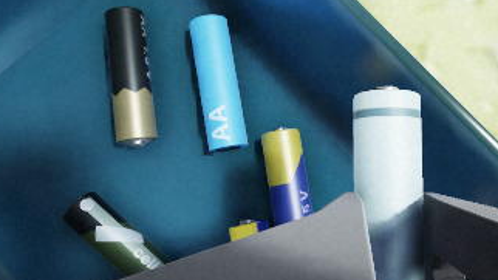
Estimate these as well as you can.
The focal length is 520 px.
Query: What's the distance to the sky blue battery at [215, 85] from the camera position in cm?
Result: The camera is 18.4 cm from the sky blue battery at [215, 85].
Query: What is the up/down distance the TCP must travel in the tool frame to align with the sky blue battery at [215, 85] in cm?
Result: 0.8 cm up in the wrist view.
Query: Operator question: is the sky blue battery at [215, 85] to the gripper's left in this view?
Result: Yes
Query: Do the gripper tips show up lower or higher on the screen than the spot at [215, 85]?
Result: In the frame, the gripper tips appear lower than the spot at [215, 85].
